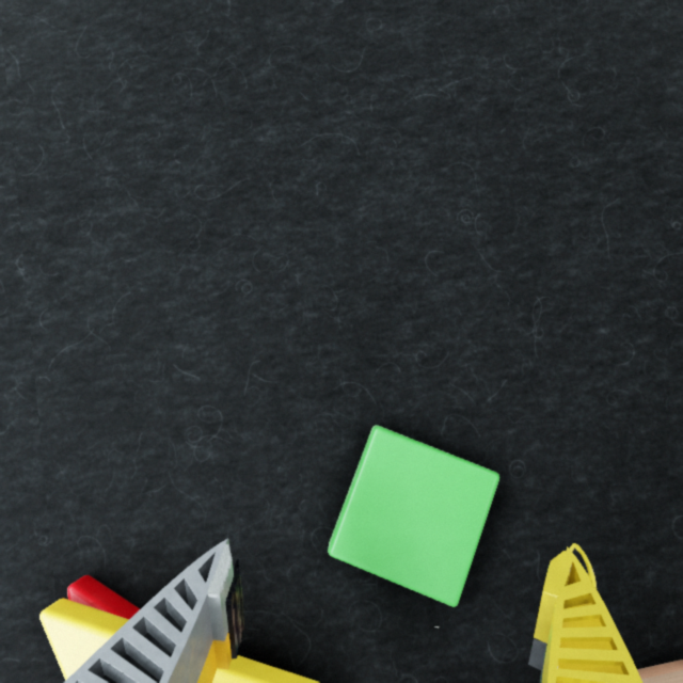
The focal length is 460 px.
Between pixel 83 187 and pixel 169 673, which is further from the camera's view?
pixel 83 187

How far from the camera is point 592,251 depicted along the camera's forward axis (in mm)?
138

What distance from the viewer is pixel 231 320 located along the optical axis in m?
0.14

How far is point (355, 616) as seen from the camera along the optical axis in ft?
0.41

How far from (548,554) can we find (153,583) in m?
0.11

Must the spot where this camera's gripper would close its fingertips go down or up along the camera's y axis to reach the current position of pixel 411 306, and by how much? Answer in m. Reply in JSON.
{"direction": "up", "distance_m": 0.057}

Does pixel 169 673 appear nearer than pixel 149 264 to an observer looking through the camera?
Yes

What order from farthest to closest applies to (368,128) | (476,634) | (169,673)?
1. (368,128)
2. (476,634)
3. (169,673)

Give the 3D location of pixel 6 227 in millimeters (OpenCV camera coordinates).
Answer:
(-101, -34, 141)

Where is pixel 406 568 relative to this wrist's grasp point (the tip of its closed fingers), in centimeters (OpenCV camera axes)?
(1.9, 1.1, 2.5)

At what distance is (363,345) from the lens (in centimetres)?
13.5

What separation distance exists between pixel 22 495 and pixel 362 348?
0.10 m

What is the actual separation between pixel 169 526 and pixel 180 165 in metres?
0.11

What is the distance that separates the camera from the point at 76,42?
0.15m

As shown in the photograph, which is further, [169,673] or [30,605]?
[30,605]

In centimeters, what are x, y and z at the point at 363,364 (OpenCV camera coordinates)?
(0.6, 0.7, 13.4)

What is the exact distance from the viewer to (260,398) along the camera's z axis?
13.3cm

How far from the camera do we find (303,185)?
0.14m

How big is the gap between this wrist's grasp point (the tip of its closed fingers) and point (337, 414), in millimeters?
47

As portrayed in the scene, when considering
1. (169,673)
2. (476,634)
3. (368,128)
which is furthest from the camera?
(368,128)

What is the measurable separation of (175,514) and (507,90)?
6.35 inches

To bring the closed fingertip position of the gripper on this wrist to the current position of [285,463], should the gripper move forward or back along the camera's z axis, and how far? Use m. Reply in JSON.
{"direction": "forward", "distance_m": 0.037}

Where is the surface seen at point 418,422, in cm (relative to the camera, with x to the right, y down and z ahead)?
(2.2, 2.3, 13.1)

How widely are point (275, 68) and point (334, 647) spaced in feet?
0.56

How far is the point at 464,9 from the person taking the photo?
150 mm

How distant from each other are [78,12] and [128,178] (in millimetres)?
61

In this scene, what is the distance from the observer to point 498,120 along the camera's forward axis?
0.14m
